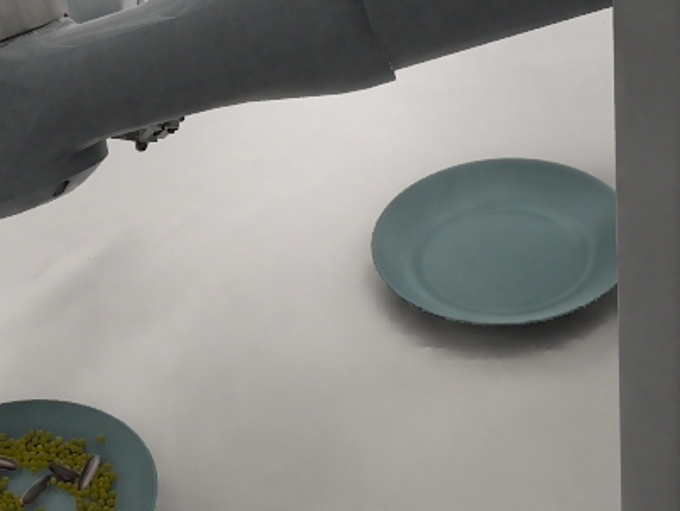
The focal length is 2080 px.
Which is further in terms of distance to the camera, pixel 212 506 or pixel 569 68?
pixel 569 68

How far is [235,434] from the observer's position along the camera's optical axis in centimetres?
133.6

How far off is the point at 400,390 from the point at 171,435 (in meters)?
0.15

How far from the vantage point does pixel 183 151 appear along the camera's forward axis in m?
1.59

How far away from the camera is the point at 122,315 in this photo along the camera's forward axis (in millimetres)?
1439

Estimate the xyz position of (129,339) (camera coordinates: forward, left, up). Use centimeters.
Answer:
(141.9, 14.4, -5.7)

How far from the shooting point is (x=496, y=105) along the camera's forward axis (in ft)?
5.23

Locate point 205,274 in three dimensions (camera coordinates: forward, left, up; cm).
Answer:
(146.6, 9.5, -1.4)

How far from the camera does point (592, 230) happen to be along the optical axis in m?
1.45

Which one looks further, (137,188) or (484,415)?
(137,188)

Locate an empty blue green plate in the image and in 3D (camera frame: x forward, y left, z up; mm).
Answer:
(552, 259), at (1435, -146, -3)

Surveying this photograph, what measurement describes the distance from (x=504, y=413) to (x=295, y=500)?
148 mm

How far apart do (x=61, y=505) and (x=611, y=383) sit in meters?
0.36

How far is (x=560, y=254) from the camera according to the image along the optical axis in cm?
143.9

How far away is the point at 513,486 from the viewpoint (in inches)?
50.29

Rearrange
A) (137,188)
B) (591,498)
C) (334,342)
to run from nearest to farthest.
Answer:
(591,498)
(334,342)
(137,188)

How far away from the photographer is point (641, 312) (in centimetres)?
78.1

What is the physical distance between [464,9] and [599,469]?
1.885 feet
